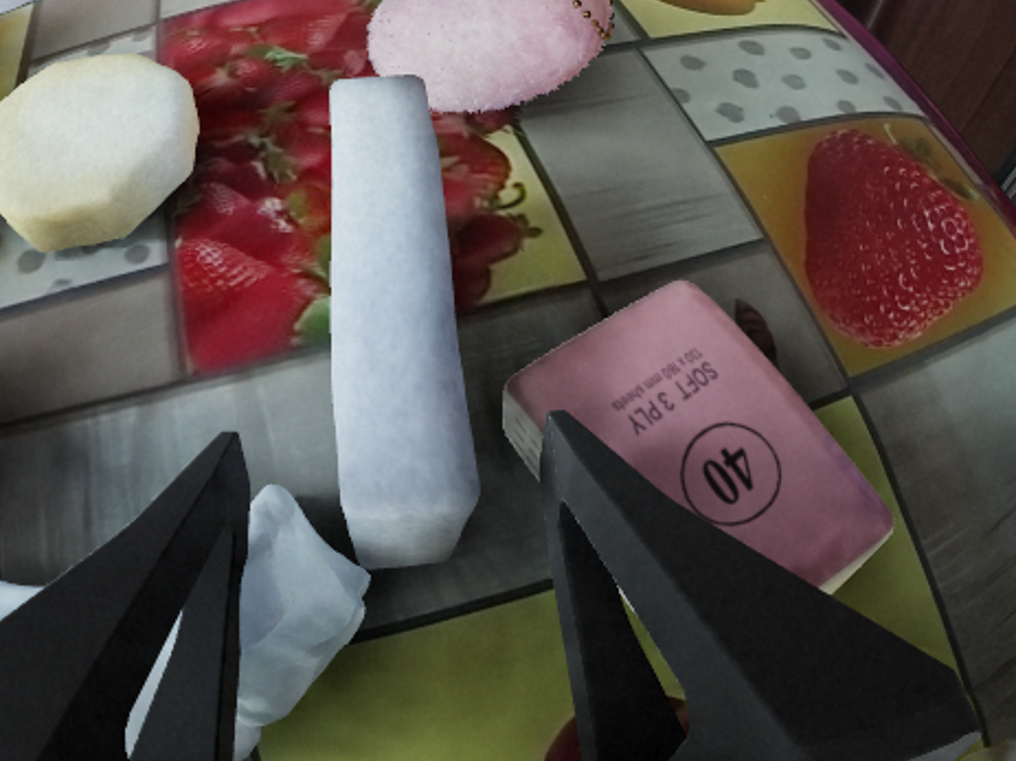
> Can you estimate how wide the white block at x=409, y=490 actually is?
Roughly 20 mm
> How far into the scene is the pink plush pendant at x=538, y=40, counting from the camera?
Roughly 164 mm
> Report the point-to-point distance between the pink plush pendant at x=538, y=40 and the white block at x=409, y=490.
Roughly 118 mm
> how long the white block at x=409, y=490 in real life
Roughly 97 mm
